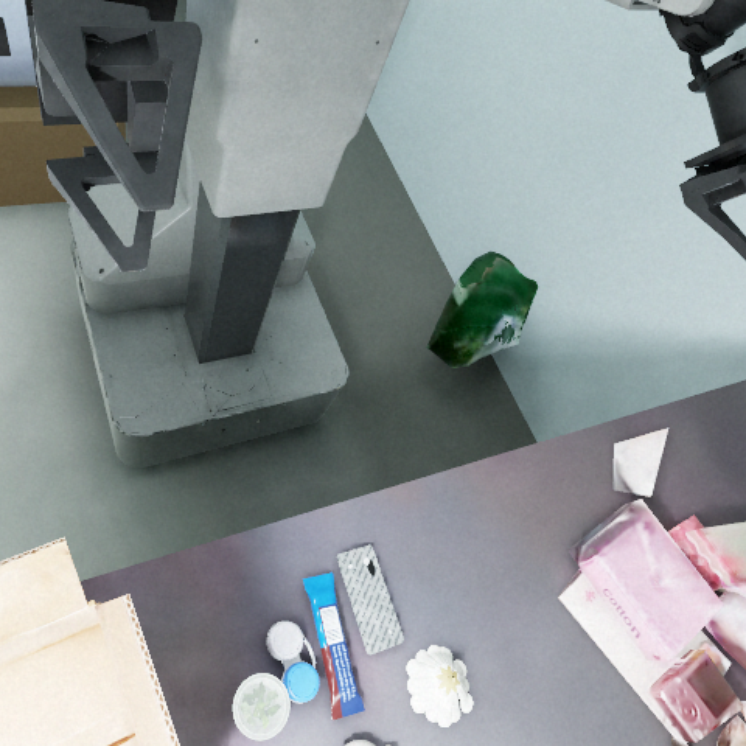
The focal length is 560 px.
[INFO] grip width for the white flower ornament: 2 in.
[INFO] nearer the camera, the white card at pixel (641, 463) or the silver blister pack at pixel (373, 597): The silver blister pack.
